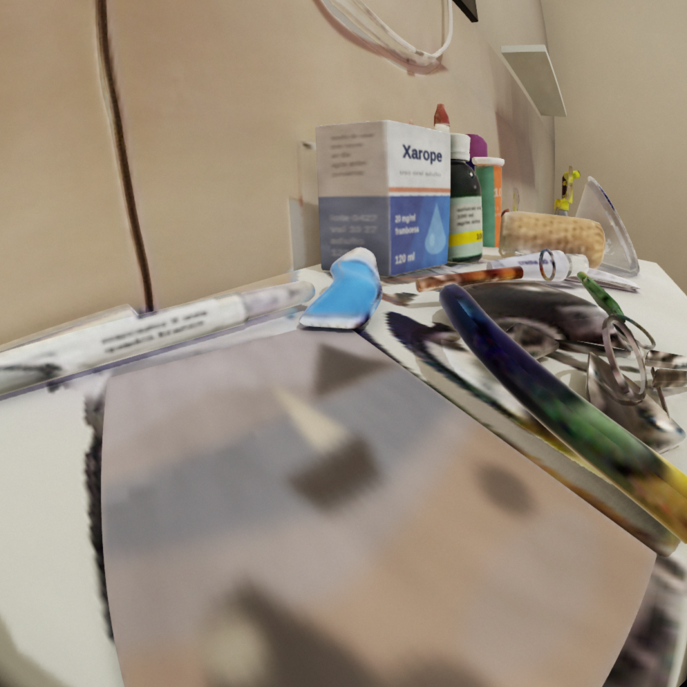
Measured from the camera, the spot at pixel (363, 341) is 11.9 cm away.
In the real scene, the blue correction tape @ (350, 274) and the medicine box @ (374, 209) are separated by 6.7 cm, point to point.
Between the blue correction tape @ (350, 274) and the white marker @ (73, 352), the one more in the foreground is the white marker.
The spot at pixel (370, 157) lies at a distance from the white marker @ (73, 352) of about 16.9 cm.
